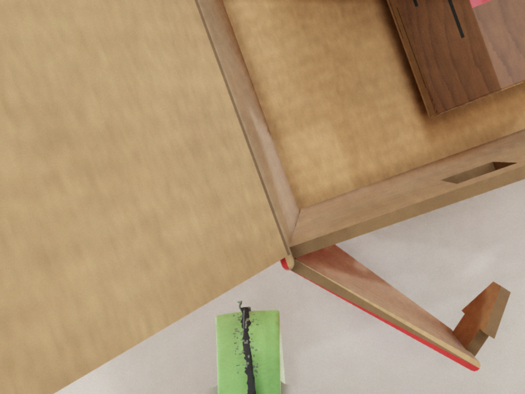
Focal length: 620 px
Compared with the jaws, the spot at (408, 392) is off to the right.
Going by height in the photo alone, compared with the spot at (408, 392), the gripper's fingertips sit higher.
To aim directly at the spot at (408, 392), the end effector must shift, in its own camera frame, down.
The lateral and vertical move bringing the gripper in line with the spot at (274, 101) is 1 centimetre right and 4 centimetres up.
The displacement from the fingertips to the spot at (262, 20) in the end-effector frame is 0 centimetres right, 6 centimetres up and 10 centimetres forward.
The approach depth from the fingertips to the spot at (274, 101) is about 9 centimetres.
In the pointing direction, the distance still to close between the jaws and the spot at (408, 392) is 5 centimetres.
